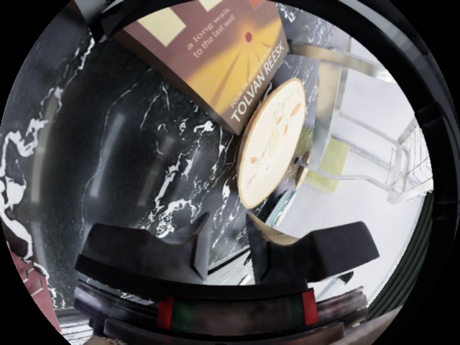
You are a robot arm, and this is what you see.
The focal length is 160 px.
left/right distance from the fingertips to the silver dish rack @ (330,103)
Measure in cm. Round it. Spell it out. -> Right: sixteen centimetres.
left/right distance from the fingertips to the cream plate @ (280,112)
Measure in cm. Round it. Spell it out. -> Right: eight centimetres.
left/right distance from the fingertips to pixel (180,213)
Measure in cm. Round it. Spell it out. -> Left: five centimetres.
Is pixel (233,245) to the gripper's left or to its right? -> Right.
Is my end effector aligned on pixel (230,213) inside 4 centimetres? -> Nope.
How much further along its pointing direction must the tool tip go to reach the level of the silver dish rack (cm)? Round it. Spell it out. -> Fourteen centimetres.
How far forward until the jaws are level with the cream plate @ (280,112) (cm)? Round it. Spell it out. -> Thirteen centimetres.
